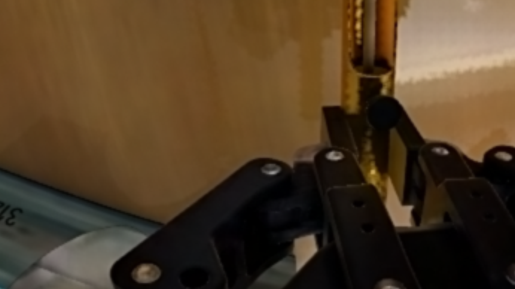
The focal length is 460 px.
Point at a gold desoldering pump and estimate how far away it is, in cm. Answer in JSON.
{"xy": [371, 90], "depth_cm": 14.8}
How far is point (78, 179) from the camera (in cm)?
28.1
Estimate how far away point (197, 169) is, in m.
0.28
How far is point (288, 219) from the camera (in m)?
0.12
